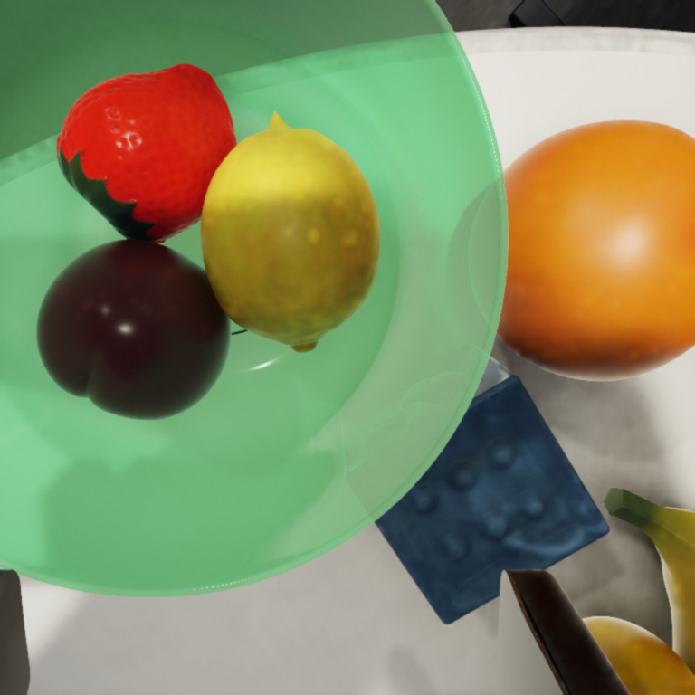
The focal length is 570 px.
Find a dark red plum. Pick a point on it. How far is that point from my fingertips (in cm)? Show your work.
Where the fingertips would meet: pixel (267, 595), depth ≈ 9.1 cm
Dark red plum: pixel (164, 346), depth ≈ 14.7 cm
Ahead = object depth − fingertip depth = 14.7 − 9.1 = 5.6 cm
Right of the fingertips ≈ -3.5 cm
Down from the fingertips ≈ -4.0 cm
Total distance = √(ahead² + right² + down²) = √(5.6² + (-3.5)² + (-4.0)²) = 7.7 cm
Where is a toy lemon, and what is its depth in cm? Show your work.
Position in the image: (285, 259)
Edge pixels: (244, 328), (336, 144)
Size in pixels = √((336 − 244)² + (328 − 144)²) = 206 px
Physical size ≈ 5.5 cm
Depth = focal length × physical size ÷ size in pixels = 570 × 5.5 ÷ 206 = 15.2 cm
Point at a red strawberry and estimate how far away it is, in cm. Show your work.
Position in the image: (150, 159)
Edge pixels: (93, 207), (214, 81)
Size in pixels = √((214 − 93)² + (207 − 81)²) = 175 px
Physical size ≈ 4.9 cm
Depth = focal length × physical size ÷ size in pixels = 570 × 4.9 ÷ 175 = 16.0 cm
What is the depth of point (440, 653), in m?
0.222
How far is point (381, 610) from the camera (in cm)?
21.8
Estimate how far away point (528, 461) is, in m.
0.156
